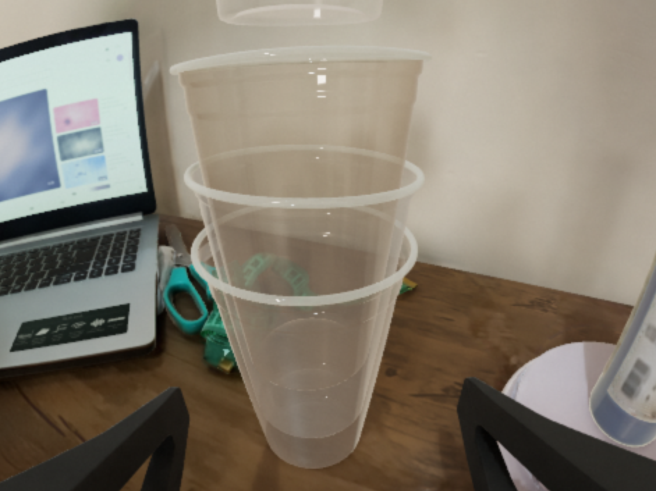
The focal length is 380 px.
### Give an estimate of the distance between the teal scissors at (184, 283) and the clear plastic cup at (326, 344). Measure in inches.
8.6 in or so.

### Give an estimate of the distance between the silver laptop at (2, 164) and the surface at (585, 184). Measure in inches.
24.5 in or so.

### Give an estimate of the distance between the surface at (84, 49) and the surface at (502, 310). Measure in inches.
19.8 in or so.

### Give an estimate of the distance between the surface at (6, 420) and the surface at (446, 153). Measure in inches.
15.8 in or so.

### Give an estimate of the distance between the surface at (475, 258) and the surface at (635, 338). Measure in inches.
9.2 in or so.

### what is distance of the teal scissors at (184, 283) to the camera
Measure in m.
Depth: 0.295 m.

